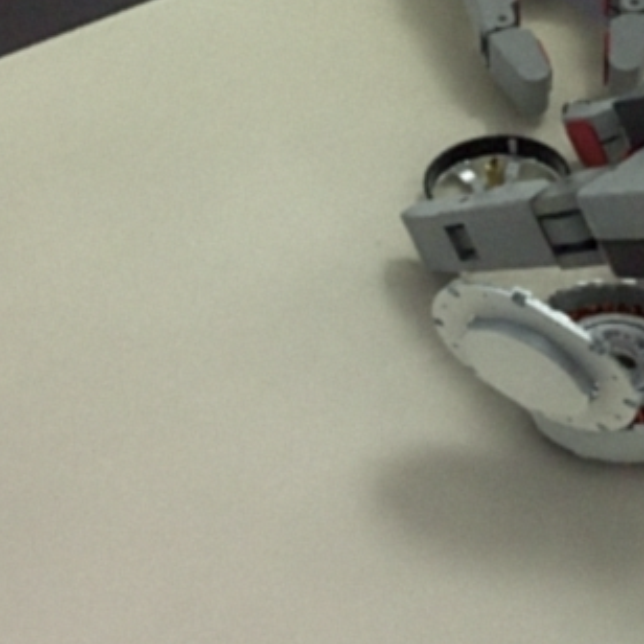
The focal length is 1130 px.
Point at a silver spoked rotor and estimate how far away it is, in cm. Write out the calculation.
Position in the image: (465, 155)
Endpoints: (424, 173), (557, 151)
Size in pixels = √((557 - 424)² + (173 - 151)²) = 135 px
Actual size ≈ 8.0 cm
Distance = focal length · actual size / size in pixels = 1130 · 8.0 / 135 = 67.0 cm
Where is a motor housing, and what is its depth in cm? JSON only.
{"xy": [571, 373], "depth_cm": 45.8}
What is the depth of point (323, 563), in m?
0.511
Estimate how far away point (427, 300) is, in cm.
63.1
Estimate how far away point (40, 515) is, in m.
0.565
